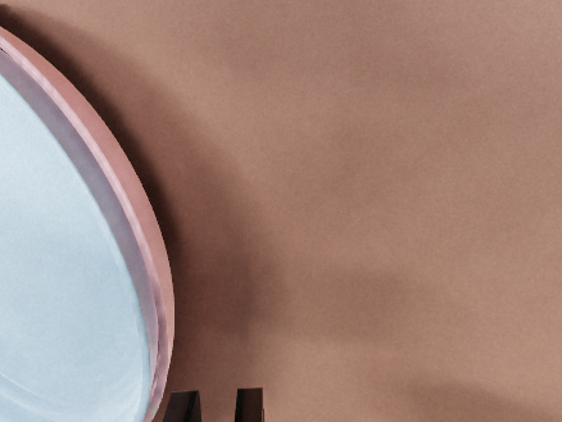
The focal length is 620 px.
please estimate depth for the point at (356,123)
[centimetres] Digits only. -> 17.0
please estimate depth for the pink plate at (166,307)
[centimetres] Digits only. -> 20.2
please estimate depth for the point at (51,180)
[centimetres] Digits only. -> 21.9
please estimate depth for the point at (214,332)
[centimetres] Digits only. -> 23.3
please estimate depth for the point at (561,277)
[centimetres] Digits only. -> 15.9
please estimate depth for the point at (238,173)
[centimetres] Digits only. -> 19.7
